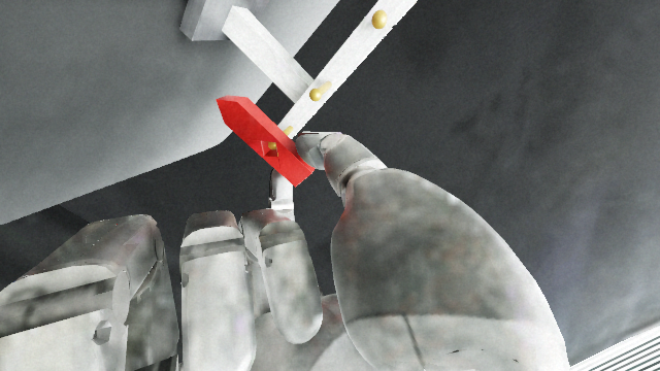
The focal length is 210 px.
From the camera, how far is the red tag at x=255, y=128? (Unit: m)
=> 0.12 m
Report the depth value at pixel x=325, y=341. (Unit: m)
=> 0.07 m
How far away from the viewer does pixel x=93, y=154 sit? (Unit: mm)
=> 137 mm
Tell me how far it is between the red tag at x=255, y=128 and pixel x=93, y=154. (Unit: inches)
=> 4 in
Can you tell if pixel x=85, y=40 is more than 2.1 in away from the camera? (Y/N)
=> Y
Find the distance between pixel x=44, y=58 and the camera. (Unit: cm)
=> 8 cm
